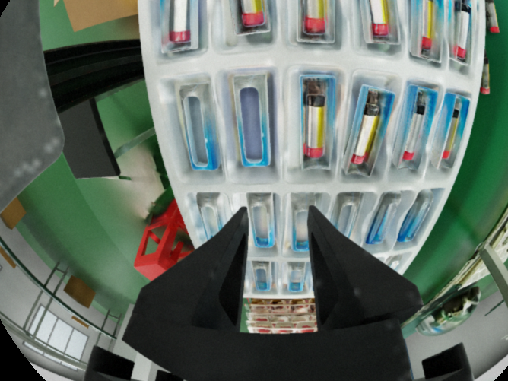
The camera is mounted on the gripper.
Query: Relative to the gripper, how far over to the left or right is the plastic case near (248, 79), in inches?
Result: left 0.9
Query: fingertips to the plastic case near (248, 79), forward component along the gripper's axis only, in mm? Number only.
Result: 71
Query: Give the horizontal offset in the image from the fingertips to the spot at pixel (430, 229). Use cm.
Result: right 20.8
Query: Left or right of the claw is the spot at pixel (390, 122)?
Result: right
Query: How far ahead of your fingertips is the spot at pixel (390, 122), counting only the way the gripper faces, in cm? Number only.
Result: 7.5
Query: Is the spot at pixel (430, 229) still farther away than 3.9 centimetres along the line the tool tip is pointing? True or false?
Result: True.
